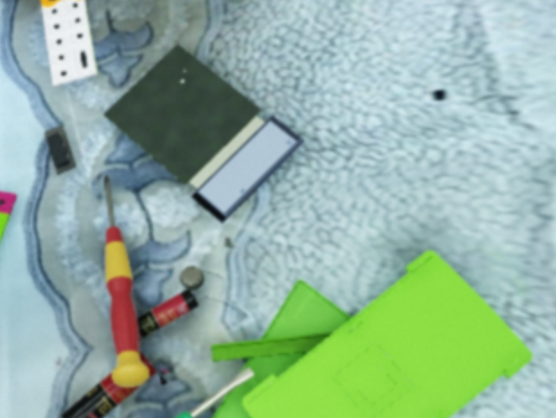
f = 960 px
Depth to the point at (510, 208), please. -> About 466 mm
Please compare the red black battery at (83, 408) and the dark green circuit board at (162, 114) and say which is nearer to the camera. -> The red black battery
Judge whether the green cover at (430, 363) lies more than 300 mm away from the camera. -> Yes
